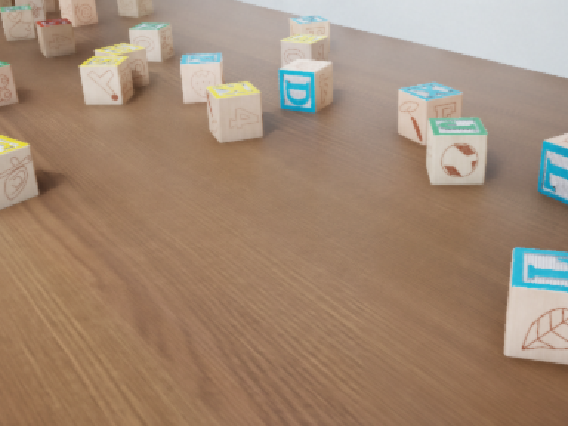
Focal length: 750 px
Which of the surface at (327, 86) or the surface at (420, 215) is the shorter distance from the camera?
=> The surface at (420, 215).
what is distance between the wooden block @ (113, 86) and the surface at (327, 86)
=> About 0.160 meters.
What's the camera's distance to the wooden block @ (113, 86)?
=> About 0.562 meters.
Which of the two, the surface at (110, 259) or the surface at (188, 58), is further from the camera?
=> The surface at (188, 58).
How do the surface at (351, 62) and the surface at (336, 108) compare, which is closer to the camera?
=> The surface at (336, 108).
